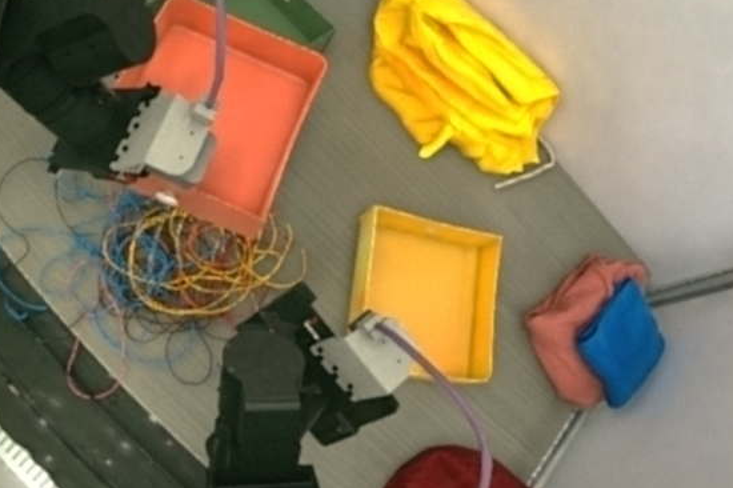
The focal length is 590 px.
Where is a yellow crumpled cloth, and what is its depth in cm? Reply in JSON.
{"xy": [419, 78], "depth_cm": 83.2}
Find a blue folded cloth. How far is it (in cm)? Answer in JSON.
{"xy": [611, 336], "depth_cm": 79.9}
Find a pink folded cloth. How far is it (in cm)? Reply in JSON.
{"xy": [592, 276], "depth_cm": 86.6}
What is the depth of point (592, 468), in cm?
79.6
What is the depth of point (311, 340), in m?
0.477
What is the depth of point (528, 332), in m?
0.839
